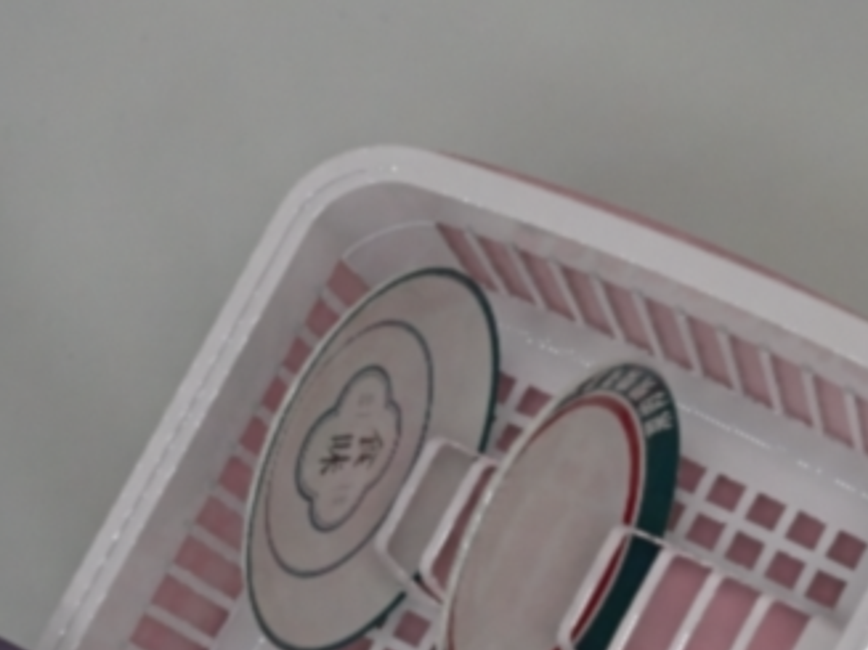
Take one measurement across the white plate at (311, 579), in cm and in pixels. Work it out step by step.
True span ≈ 17.8 cm
Opposite edges: (265, 639), (466, 275)
Span in pixels = √((466 - 265)² + (639 - 275)²) = 416 px
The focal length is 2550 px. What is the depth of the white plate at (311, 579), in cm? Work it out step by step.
Distance from the camera = focal length · true span / span in pixels = 2550 · 17.8 / 416 = 109.1 cm
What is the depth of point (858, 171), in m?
1.173
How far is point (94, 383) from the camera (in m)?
1.249
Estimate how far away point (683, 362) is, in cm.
113.1
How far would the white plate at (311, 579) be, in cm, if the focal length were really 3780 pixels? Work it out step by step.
Distance from the camera = focal length · true span / span in pixels = 3780 · 17.8 / 416 = 161.7 cm
